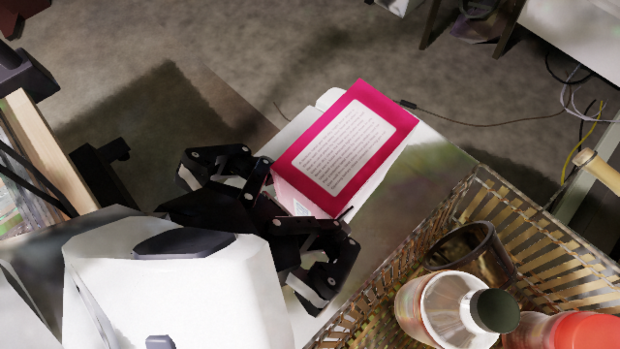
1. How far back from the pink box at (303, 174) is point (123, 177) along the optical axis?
121.4 centimetres
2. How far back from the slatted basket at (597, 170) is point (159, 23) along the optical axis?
145.9 centimetres
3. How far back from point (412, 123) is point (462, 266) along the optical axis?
5.4 centimetres
